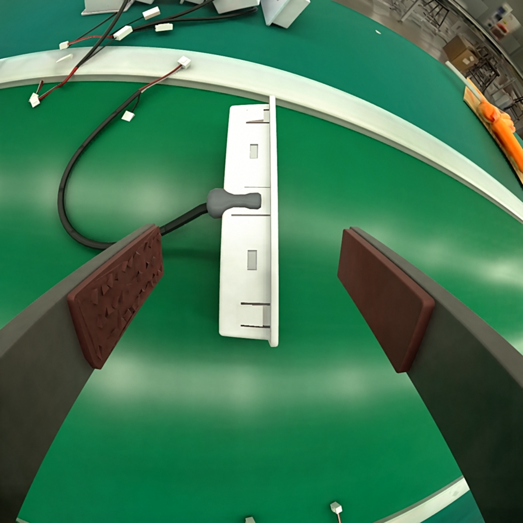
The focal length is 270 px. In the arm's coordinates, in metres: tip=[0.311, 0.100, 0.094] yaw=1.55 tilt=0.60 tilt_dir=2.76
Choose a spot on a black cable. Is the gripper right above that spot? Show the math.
Black cable: at (60, 202)
Where the gripper would land: (237, 263)
Offset right in the picture ≈ -0.118 m
Offset up in the picture ≈ 0.043 m
Picture right, in the arm's axes = (cos(yaw), sin(yaw)) = (cos(1.55), sin(1.55)) = (0.021, 1.000)
Picture up, in the arm's axes = (-sin(yaw), cos(yaw)) = (-1.000, 0.021)
Move = offset right × picture right + offset up × picture up = -0.118 × (0.021, 1.000) + 0.043 × (-1.000, 0.021) = (-0.045, -0.117) m
Target = tip + move = (0.311, 0.100) + (-0.045, -0.117) = (0.266, -0.017) m
Distance to move = √((-0.045)² + (-0.117)²) = 0.125 m
Lined up (within 0.02 m)? 0.125 ≥ 0.02, so no
